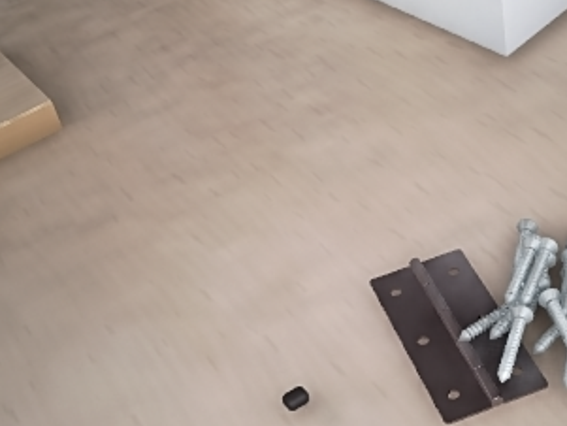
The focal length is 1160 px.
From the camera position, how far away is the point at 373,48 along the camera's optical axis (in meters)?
0.52

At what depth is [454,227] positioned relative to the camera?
0.41 m

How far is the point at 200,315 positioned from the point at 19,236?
9.6 cm

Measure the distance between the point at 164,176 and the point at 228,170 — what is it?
1.03 inches

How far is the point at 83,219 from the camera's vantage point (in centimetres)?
46.0

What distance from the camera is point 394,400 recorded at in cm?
35.4

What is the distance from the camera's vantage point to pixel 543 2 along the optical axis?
19.34 inches

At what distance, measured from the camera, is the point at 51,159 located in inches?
19.60

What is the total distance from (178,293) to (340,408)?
0.281 feet

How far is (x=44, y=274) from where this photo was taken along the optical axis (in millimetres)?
439

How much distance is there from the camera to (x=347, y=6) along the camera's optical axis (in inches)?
21.63

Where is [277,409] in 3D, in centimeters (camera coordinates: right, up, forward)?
(-0.2, -6.1, 36.2)

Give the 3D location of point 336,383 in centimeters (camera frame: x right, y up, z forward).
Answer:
(1.7, -5.4, 36.5)

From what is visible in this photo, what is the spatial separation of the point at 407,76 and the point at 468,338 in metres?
0.17

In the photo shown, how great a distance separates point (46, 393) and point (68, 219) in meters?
0.09

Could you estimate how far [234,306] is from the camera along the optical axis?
15.89 inches

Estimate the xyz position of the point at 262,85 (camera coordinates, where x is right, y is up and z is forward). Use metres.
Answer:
(-0.009, 0.054, 0.510)
